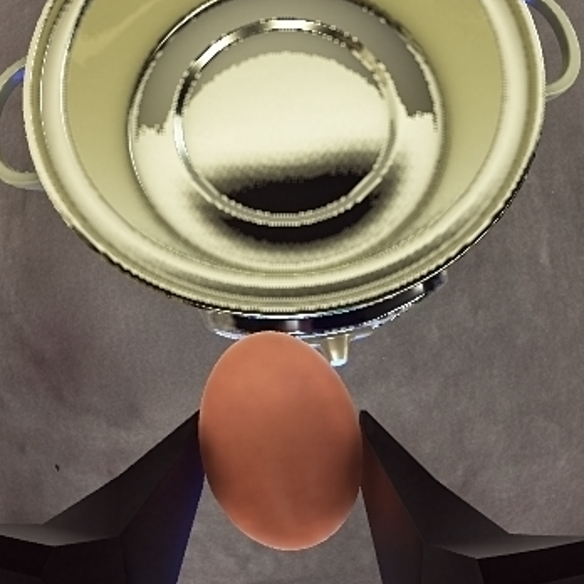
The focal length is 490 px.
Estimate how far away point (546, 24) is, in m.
0.335
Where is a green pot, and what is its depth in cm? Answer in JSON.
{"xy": [190, 74], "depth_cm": 28.2}
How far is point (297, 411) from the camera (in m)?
0.108
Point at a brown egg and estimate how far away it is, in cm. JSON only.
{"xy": [284, 447], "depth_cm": 10.5}
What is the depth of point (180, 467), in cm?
10.8
